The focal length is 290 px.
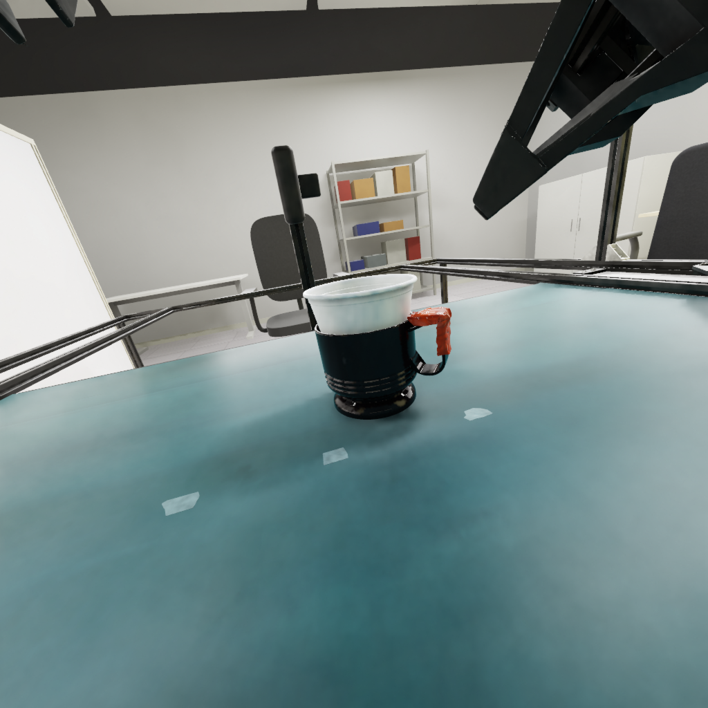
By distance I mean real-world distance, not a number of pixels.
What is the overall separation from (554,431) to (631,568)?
0.077 meters

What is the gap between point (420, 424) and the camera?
7.61 inches

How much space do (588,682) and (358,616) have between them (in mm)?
65

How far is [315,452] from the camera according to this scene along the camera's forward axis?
183 mm

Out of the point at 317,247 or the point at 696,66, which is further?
the point at 317,247

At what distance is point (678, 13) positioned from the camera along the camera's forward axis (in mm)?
89

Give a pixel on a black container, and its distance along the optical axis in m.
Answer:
(360, 391), 0.198 m

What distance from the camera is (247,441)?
20.6cm

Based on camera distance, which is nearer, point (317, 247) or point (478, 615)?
point (478, 615)

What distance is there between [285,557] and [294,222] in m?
0.404

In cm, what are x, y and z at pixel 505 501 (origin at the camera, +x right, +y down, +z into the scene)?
(6.8, 6.7, 13.1)

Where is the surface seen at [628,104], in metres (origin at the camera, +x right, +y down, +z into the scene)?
(0.096, -0.088, 0.101)

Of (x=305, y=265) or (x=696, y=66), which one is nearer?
(x=696, y=66)

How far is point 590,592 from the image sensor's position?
0.095 meters

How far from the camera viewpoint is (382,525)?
130 millimetres

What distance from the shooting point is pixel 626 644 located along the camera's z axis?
0.083 metres

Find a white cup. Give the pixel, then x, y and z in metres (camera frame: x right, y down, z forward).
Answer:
(388,301), at (0.021, -0.033, 0.178)

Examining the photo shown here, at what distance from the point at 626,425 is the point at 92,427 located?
40.7 cm

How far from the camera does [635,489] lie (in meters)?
0.127
